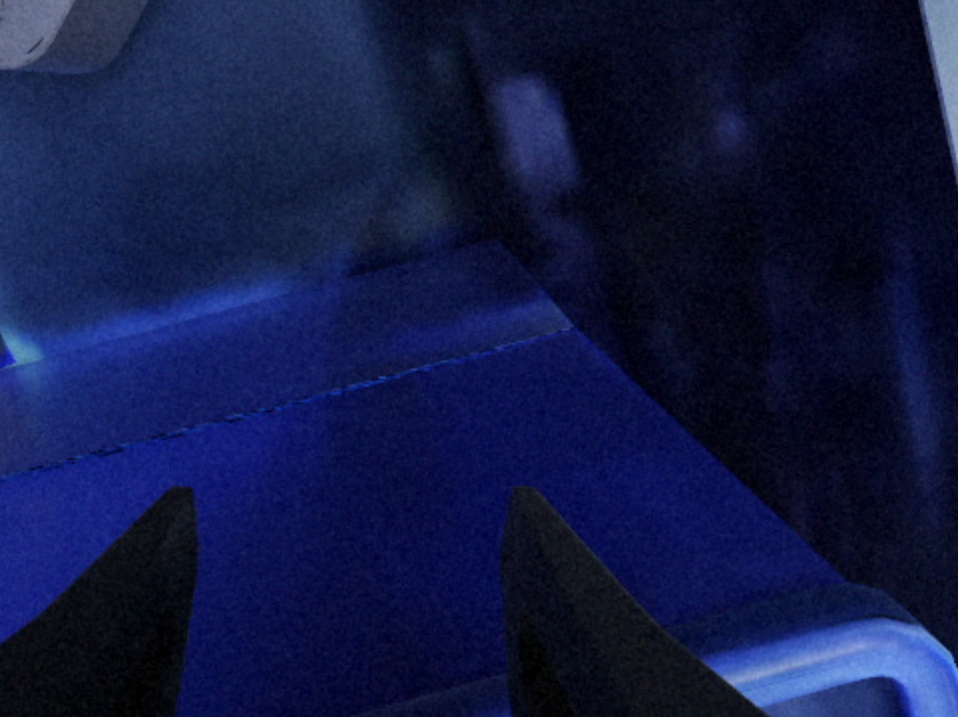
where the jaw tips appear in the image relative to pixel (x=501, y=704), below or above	above
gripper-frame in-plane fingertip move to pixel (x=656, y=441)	13cm right, 18cm down
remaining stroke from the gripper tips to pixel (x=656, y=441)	22cm
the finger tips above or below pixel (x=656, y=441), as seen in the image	below
